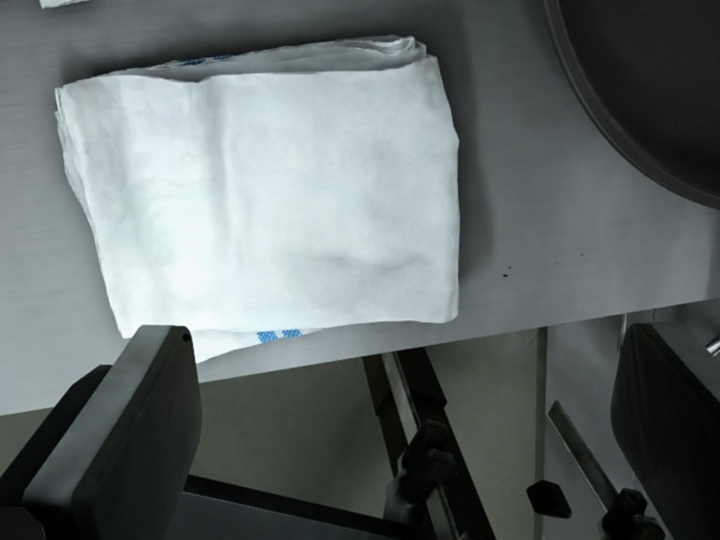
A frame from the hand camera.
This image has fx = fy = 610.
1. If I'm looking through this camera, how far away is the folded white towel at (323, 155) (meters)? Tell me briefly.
The camera is separated from the folded white towel at (323, 155) by 0.292 m.
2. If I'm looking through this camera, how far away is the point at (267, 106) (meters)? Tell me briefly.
The camera is separated from the point at (267, 106) by 0.280 m.
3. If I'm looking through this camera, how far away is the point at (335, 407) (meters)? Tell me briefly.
The camera is separated from the point at (335, 407) by 1.549 m.
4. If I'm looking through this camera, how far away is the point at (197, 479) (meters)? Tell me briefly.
The camera is separated from the point at (197, 479) by 0.371 m.
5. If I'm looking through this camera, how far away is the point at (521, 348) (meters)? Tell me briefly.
The camera is separated from the point at (521, 348) by 1.538 m.
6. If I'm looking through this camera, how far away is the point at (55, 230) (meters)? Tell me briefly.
The camera is separated from the point at (55, 230) by 0.320 m.
